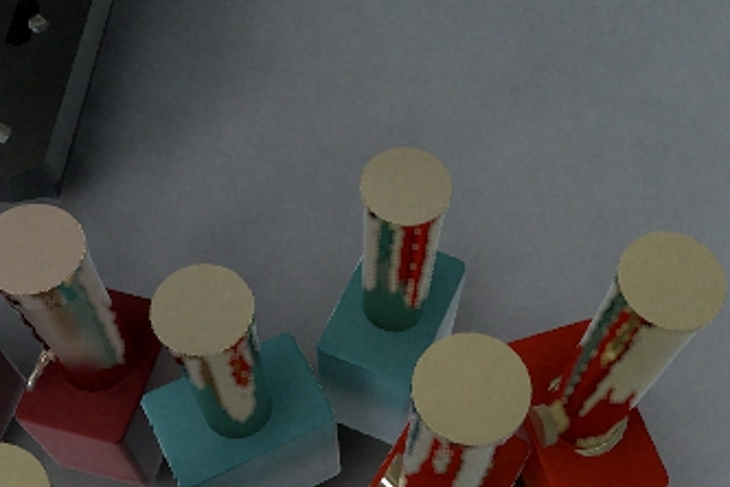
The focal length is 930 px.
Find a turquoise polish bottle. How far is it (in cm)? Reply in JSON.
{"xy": [268, 479], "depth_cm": 18.3}
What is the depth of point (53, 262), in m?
0.141
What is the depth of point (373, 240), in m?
0.154
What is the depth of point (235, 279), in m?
0.136
